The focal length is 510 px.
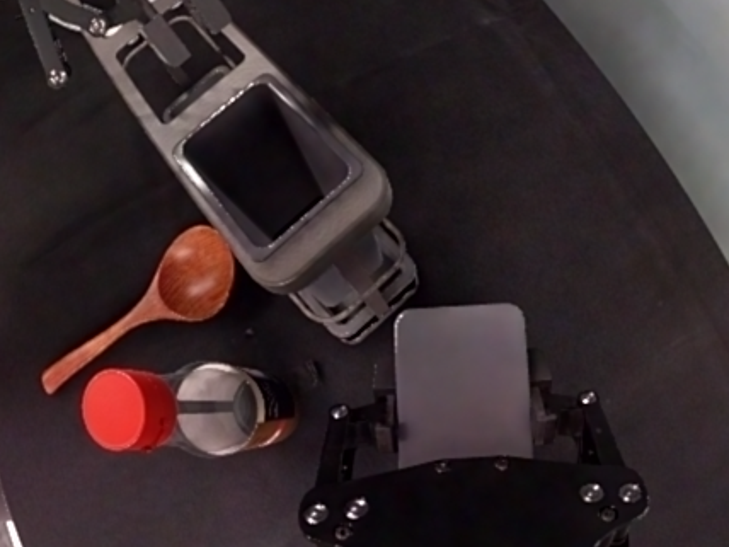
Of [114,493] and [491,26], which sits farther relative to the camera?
[491,26]

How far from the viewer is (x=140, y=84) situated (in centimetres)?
40.2

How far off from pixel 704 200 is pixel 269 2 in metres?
0.703

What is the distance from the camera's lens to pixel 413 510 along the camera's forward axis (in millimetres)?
117

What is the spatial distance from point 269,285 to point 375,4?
317mm

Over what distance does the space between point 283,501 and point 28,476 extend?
225mm

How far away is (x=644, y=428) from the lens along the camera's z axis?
0.919 feet

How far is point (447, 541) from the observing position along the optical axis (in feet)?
0.354

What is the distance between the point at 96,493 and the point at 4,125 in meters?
0.371

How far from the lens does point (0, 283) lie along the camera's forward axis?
1.234 feet

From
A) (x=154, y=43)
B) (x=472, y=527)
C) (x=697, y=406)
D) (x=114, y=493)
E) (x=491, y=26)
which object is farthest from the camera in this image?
(x=491, y=26)

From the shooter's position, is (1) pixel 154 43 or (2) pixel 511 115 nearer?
(1) pixel 154 43

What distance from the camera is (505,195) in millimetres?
330

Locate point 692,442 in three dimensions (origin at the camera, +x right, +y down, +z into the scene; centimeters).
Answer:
(21.0, 11.6, 27.2)

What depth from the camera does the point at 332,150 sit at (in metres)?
0.177

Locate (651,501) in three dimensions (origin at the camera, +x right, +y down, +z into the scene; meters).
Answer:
(0.179, 0.152, 0.268)

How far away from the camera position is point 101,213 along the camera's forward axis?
37.5 centimetres
